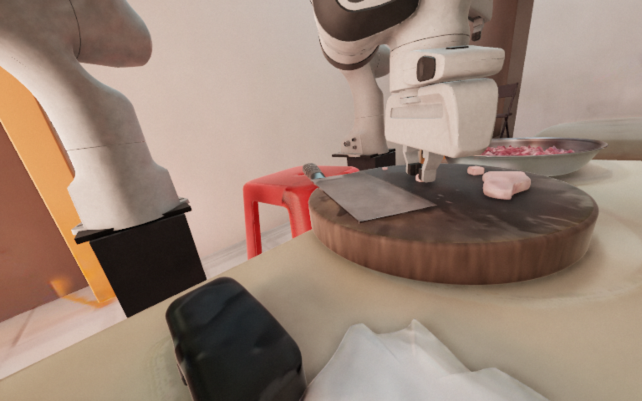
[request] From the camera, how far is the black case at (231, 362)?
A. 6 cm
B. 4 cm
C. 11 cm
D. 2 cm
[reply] C
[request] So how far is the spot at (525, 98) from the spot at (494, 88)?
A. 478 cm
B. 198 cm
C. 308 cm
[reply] B
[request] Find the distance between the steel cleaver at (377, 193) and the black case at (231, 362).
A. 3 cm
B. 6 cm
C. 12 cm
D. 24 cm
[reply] D
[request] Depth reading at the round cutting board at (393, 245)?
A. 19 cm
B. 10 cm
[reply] A
